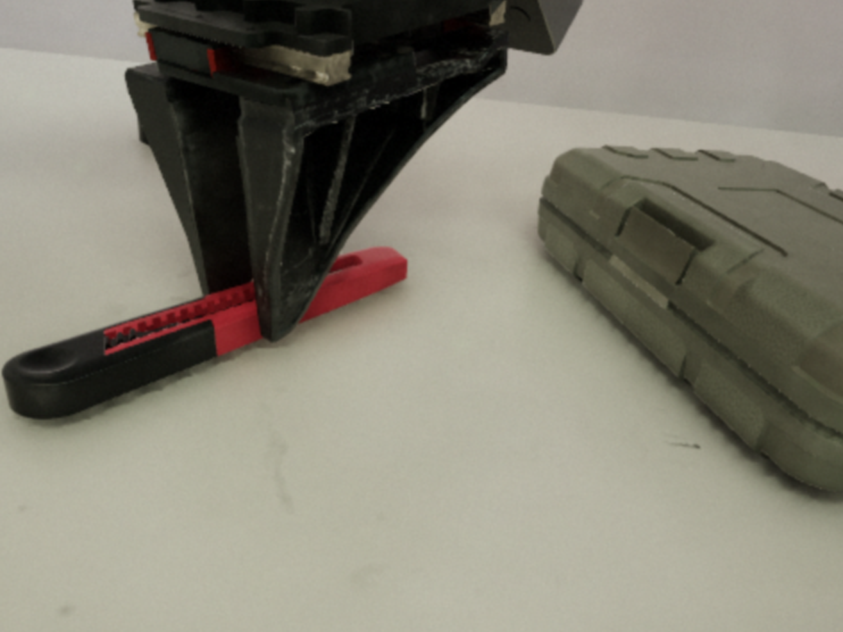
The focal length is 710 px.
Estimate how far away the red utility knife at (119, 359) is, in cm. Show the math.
Actual span ~ 7.5 cm
Edge pixels: (7, 395), (257, 317)
Span in the image = sqrt((257 - 7)**2 + (395 - 317)**2) = 262 px
Distance = focal length * actual span / span in the image = 710 * 7.5 / 262 = 20.3 cm
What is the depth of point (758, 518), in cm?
19.0
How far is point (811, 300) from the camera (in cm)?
19.6
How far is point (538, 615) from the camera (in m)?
0.155
